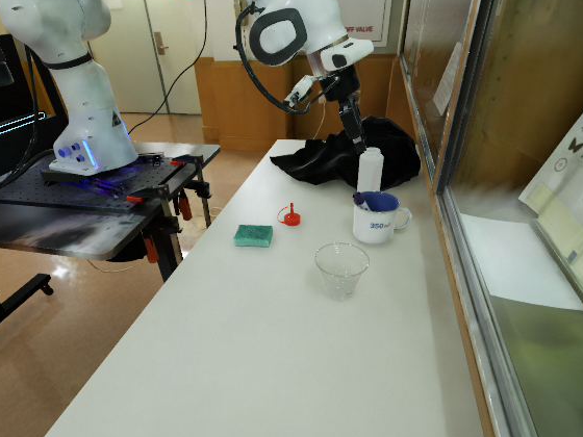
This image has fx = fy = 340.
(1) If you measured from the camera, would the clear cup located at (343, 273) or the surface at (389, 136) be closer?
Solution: clear cup located at (343, 273)
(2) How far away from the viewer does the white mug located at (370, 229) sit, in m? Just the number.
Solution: 0.726
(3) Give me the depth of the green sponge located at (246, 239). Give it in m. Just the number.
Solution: 0.748
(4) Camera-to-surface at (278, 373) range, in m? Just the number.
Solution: 0.490
